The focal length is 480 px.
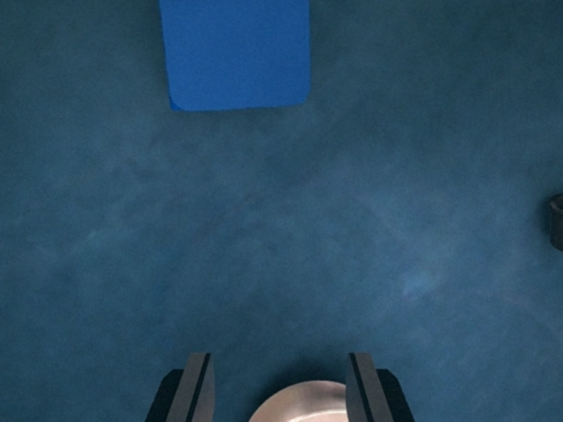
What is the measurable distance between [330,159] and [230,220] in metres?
0.068

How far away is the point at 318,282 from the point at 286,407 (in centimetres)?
7.7

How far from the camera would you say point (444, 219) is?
0.307 metres

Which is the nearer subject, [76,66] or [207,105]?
[207,105]

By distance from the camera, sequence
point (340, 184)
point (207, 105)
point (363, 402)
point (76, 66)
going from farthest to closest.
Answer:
point (340, 184) → point (76, 66) → point (207, 105) → point (363, 402)

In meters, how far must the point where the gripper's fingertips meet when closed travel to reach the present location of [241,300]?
0.150

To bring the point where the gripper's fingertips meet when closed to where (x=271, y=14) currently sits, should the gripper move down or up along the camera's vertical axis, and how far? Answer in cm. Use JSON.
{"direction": "up", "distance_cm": 13.6}

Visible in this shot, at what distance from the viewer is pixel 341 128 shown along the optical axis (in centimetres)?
27.7

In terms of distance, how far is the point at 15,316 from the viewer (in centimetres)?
28.0

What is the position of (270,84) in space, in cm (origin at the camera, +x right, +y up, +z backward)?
(-0.5, 5.4, -20.5)

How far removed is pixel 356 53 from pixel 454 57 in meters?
0.058

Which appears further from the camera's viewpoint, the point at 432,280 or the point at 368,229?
the point at 432,280

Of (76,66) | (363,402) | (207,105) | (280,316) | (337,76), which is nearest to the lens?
(363,402)

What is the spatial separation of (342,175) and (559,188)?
0.487ft

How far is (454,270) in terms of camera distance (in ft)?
1.053

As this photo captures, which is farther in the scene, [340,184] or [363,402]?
[340,184]

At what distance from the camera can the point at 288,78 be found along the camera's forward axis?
20.5cm

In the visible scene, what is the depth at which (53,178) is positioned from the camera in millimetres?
259

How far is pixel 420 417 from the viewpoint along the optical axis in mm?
357

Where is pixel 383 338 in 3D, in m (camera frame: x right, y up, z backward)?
(0.070, -0.087, -0.329)

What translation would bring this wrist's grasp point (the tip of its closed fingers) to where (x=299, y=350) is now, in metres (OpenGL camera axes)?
(0.013, -0.037, -0.167)

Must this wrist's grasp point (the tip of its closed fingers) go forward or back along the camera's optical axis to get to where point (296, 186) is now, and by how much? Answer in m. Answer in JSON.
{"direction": "forward", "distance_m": 0.131}

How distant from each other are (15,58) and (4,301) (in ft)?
0.444

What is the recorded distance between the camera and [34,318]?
282mm

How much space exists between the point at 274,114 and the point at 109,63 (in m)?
0.090

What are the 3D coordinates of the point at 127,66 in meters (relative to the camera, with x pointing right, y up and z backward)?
(-0.079, 0.075, -0.247)

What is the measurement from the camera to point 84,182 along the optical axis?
262 millimetres
